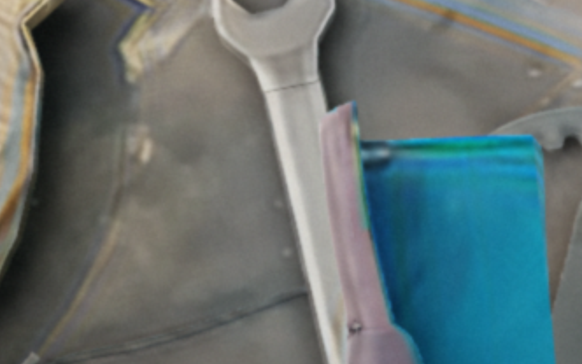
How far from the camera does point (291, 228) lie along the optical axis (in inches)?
11.28

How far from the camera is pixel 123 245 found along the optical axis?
28.5 cm

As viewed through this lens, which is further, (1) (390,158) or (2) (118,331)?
(2) (118,331)

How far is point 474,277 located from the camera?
122 millimetres

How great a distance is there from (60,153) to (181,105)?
44 mm

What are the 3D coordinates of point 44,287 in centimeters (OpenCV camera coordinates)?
(-8.1, 3.5, 28.1)

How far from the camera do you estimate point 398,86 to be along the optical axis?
302 millimetres

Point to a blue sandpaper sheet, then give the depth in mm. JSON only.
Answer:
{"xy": [419, 240], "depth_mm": 122}

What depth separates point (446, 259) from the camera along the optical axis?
0.400 ft

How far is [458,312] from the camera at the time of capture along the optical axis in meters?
0.12

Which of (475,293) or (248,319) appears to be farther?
(248,319)

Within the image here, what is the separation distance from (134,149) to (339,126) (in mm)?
196

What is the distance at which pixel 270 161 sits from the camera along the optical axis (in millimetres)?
294

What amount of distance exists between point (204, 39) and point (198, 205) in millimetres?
61

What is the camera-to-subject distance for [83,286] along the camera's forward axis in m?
0.28

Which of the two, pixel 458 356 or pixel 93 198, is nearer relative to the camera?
pixel 458 356

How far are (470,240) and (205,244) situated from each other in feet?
0.56

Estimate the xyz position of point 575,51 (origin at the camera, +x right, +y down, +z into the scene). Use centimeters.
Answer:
(9.9, -4.5, 30.5)
